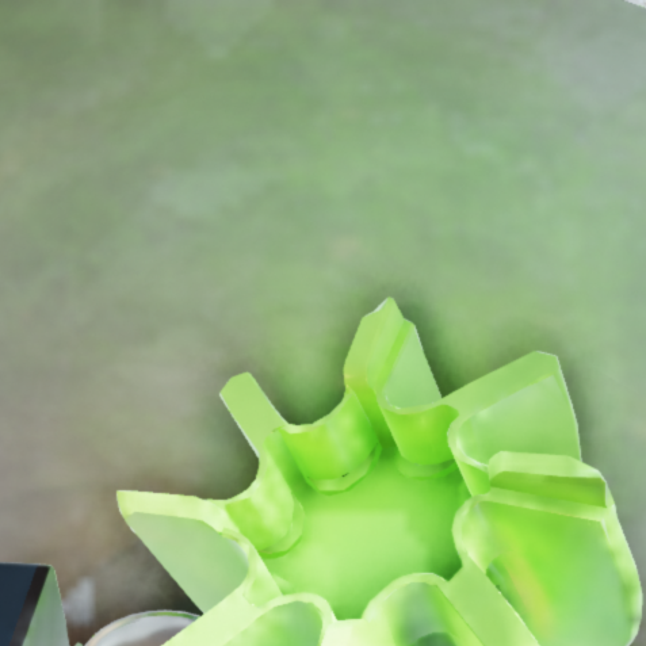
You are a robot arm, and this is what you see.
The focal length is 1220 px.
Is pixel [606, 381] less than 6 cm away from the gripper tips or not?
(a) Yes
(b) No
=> (a) Yes
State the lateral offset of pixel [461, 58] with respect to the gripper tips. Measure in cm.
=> right by 0.9 cm
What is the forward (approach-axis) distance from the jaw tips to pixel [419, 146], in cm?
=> 2.1 cm
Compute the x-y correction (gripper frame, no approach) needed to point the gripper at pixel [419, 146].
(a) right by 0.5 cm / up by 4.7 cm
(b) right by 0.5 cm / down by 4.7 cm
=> (a) right by 0.5 cm / up by 4.7 cm
